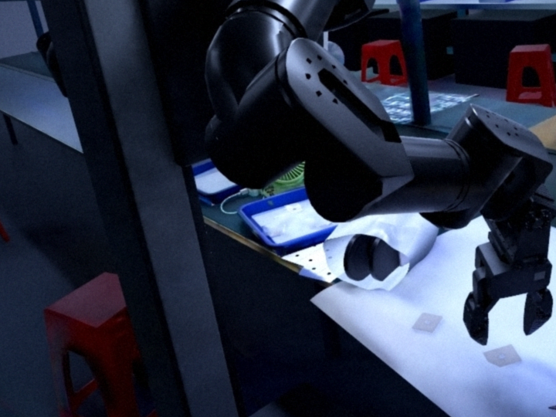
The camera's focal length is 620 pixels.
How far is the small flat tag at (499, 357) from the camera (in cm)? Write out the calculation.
True span ≈ 4.6 cm
Endpoints: (487, 361), (517, 352)
Span in the image = √((517 - 487)² + (361 - 352)²) = 31 px
Depth = focal length · true span / span in the image = 620 · 4.6 / 31 = 92.0 cm
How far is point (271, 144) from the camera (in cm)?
46.7
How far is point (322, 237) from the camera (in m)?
1.304
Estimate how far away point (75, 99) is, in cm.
82.0
